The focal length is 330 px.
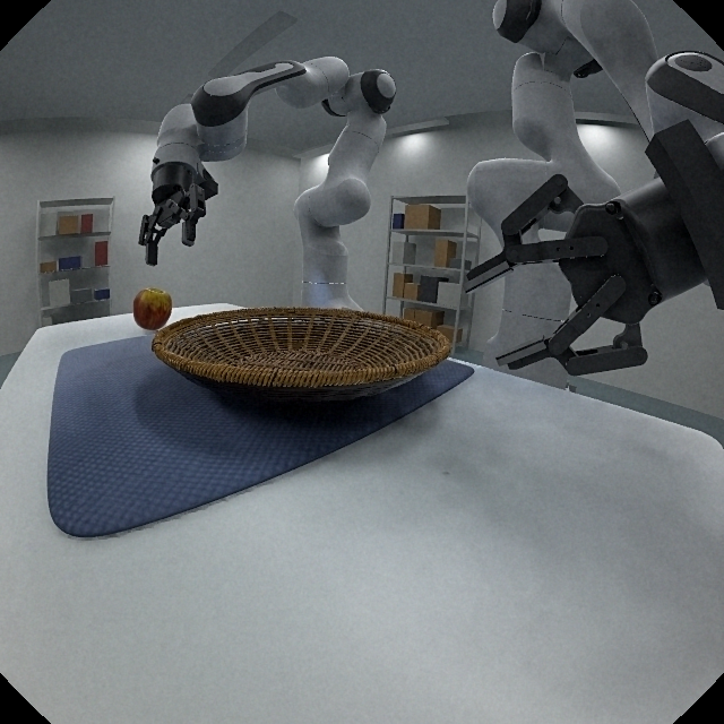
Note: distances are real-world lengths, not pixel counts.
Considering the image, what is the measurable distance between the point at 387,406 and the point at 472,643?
0.654ft

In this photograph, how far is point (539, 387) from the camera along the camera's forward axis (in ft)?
1.17

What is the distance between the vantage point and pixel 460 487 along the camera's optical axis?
178mm

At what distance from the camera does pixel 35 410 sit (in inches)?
7.70

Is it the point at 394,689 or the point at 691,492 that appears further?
the point at 691,492

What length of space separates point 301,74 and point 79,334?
667mm

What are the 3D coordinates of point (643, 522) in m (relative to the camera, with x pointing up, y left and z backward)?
(-0.096, -0.168, -0.129)

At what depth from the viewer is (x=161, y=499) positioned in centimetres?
13.5

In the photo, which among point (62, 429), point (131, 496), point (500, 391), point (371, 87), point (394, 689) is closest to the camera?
point (394, 689)

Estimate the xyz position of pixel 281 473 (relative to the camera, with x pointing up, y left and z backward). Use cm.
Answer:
(-6.4, 4.7, -17.8)

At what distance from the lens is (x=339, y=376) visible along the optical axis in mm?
190

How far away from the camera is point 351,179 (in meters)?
0.63

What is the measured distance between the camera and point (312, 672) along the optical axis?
72 mm

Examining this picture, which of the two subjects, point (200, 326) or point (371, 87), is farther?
point (371, 87)

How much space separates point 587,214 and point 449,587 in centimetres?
22.0

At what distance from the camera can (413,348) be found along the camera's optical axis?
0.34 meters

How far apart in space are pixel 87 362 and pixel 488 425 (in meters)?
0.46
